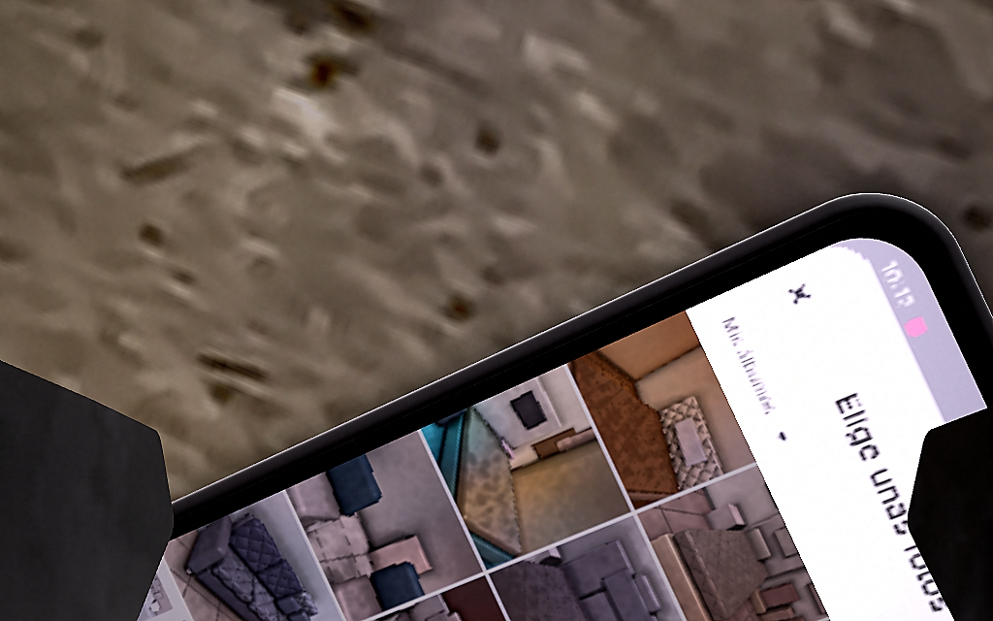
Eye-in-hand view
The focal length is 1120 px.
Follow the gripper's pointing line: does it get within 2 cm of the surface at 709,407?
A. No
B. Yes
A.
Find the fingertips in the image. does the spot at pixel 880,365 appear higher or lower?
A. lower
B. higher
B.
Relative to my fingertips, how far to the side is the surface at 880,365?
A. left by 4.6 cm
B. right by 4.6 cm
B.
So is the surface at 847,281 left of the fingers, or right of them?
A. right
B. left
A.
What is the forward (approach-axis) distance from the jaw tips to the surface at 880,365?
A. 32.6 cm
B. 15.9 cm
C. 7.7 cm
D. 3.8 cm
D.
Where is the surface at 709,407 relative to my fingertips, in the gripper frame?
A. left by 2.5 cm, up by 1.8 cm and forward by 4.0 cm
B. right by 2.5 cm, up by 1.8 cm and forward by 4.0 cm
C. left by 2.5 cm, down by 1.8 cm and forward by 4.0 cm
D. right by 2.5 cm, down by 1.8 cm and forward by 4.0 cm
D.
